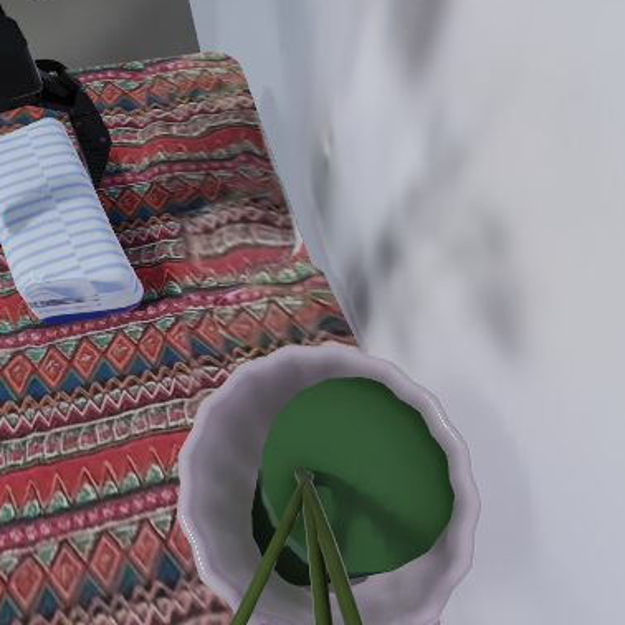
Q1. Which sits in front relative to the camera, the artificial flowers located at (379, 486) or the blue white tissue pack located at (23, 179)?
A1. The artificial flowers

Q2. How wide is the blue white tissue pack located at (23, 179), for grasping purposes? I need it in cm.
A2. Approx. 11.1 centimeters

Q3. Tell me the actual length of the blue white tissue pack located at (23, 179). I need it in cm.
A3. Approx. 23.5 centimeters

